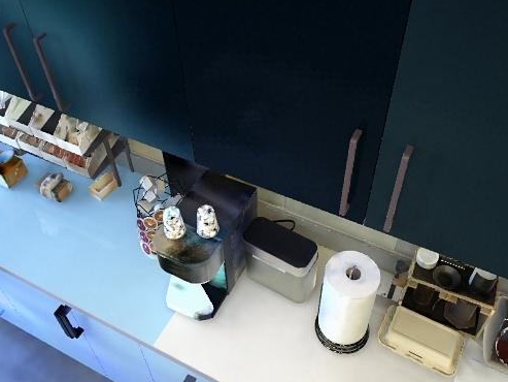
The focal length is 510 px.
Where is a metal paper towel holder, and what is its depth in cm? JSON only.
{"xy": [358, 345], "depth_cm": 157.3}
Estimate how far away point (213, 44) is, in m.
1.023
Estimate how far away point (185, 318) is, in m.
1.664
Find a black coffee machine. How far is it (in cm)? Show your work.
Position in the image: (215, 254)
Edge pixels: (181, 279), (245, 183)
Size in pixels = sqrt((245 - 181)^2 + (279 - 183)^2) = 115 px
Real size ≈ 35.2 cm
Distance from the camera = focal length * real size / size in pixels = 510 * 35.2 / 115 = 156.1 cm
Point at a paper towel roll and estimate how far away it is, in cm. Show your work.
Position in the image: (346, 313)
Edge pixels: (321, 293), (374, 301)
Size in pixels = sqrt((374 - 321)^2 + (301 - 293)^2) = 54 px
Real size ≈ 14.7 cm
Distance from the camera = focal length * real size / size in pixels = 510 * 14.7 / 54 = 138.8 cm
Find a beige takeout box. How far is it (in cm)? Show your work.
Position in the image: (430, 345)
Edge pixels: (413, 360), (431, 320)
Size in pixels = sqrt((431 - 413)^2 + (360 - 320)^2) = 44 px
Real size ≈ 13.2 cm
Distance from the camera = focal length * real size / size in pixels = 510 * 13.2 / 44 = 153.0 cm
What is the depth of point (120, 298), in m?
1.717
